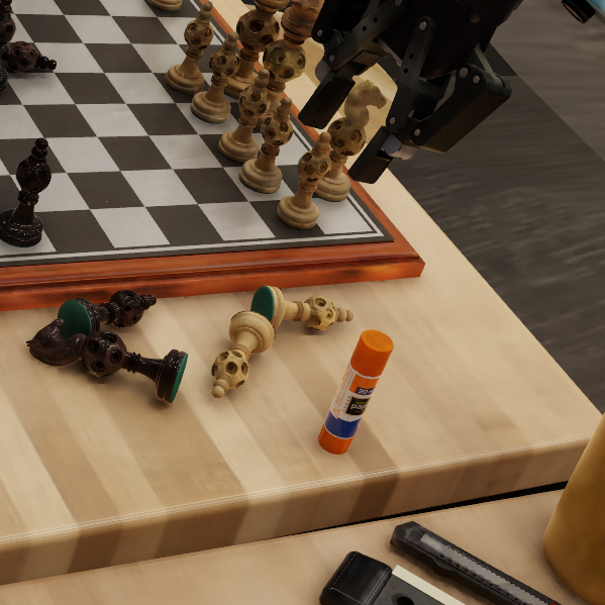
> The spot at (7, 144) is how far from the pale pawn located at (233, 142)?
approx 16.0 cm
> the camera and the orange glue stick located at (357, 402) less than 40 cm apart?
No
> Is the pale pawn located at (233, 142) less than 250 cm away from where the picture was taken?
Yes
